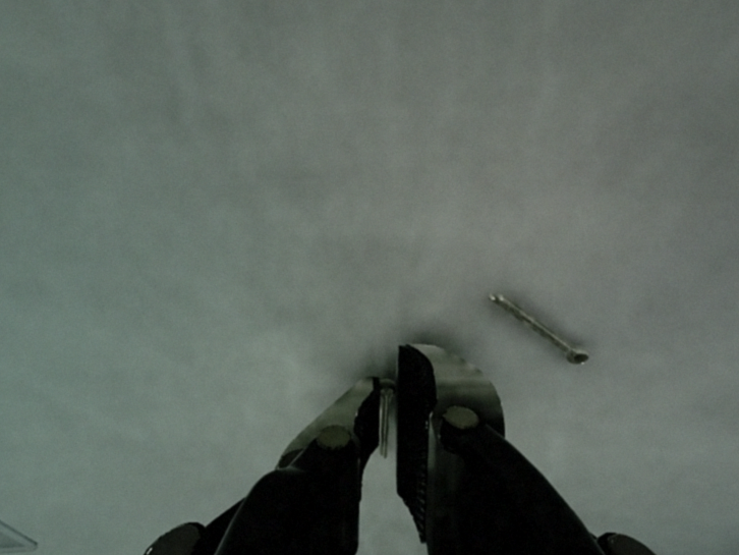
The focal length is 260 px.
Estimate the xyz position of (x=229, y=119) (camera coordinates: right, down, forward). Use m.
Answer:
(-0.037, -0.042, 0.071)

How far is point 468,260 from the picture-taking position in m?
0.09

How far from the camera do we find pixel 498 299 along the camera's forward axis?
93 mm

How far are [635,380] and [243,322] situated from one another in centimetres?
17.1

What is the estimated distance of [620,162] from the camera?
0.07 m

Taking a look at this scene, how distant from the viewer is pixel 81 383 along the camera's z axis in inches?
4.60

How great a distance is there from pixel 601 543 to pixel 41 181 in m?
0.16

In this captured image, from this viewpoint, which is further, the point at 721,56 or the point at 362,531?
the point at 362,531

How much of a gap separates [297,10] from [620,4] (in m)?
0.07

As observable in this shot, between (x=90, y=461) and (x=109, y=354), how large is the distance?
88 millimetres

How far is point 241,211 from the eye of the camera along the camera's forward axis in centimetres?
8.2

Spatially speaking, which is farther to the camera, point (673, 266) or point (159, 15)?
point (673, 266)

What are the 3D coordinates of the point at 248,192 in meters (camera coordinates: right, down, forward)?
(-0.036, -0.025, 0.080)

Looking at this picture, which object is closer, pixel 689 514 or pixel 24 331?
pixel 24 331

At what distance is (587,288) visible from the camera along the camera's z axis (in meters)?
0.09

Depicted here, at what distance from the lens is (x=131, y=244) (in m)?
0.09

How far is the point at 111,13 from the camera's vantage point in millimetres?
62

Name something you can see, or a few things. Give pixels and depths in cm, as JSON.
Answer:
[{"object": "silver cotter pin", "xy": [383, 449], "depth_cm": 13.1}]
